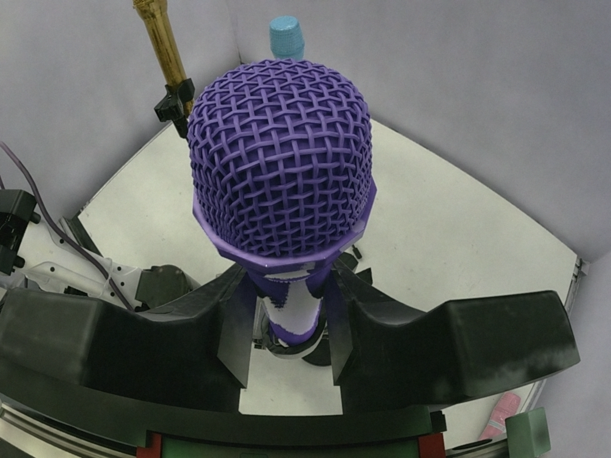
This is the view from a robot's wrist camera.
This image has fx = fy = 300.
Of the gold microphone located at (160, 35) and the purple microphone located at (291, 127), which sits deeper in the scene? The gold microphone
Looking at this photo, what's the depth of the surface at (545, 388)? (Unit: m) 0.447 m
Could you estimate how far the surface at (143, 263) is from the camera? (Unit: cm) 60.1 cm
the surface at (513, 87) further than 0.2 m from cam Yes
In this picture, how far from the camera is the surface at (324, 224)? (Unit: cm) 6.6 cm
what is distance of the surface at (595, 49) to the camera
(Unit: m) 0.251 m
